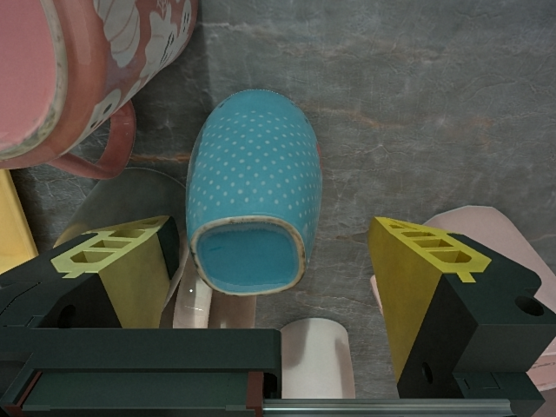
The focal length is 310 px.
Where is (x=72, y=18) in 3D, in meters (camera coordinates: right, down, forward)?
(-0.045, -0.041, 0.068)

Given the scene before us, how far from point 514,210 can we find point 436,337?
0.717ft

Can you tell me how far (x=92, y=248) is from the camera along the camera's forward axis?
0.101 m

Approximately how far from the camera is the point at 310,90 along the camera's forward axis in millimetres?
191

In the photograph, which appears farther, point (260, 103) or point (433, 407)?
point (260, 103)

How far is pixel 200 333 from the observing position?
6.4cm

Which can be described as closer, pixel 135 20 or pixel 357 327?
pixel 135 20

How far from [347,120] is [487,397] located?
16.3 centimetres

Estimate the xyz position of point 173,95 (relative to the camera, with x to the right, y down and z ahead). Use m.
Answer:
(-0.064, -0.069, 0.192)

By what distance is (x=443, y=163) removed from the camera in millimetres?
223

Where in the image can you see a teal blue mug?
(268,236)

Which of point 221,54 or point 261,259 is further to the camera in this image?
point 221,54

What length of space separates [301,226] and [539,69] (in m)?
0.179

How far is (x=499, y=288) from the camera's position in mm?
79

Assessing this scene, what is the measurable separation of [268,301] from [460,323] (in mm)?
256

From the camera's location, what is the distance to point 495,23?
17.0cm

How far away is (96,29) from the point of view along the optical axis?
0.236 ft

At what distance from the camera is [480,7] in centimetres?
16.5
